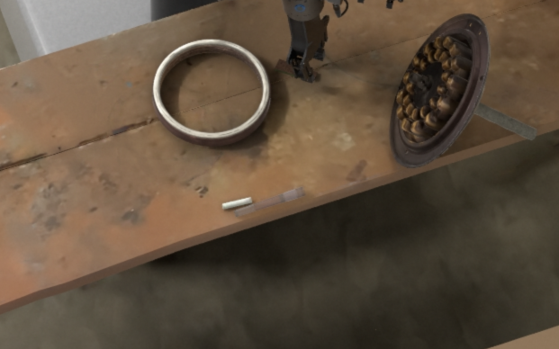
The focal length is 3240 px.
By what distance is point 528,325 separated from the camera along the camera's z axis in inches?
192.95

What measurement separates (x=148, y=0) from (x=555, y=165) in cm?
69.6

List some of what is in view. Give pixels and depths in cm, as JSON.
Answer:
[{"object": "clear plastic tube", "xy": [301, 193], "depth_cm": 440.5}, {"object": "large round ring", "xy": [246, 129], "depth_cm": 444.4}, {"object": "fan stator", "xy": [458, 73], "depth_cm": 433.4}]

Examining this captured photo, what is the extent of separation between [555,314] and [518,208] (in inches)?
7.53

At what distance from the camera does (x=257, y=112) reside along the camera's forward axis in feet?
14.616

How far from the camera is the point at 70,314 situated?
4.891 metres

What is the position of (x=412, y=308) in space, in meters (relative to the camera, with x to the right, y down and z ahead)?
(0.202, 0.204, 4.910)

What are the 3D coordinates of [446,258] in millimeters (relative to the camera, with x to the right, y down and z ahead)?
(256, 129, 4956)

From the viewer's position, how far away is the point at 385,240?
4.969 m

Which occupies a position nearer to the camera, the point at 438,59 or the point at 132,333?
the point at 438,59

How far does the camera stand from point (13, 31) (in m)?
5.008

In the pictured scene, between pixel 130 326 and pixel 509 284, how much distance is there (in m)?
0.583

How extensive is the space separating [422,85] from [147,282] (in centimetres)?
73.0

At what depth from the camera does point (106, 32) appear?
4.842m

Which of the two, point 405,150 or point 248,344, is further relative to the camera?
point 248,344

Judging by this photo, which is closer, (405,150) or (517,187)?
(405,150)

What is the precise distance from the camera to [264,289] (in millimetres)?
4921

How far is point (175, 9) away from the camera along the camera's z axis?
473.2cm
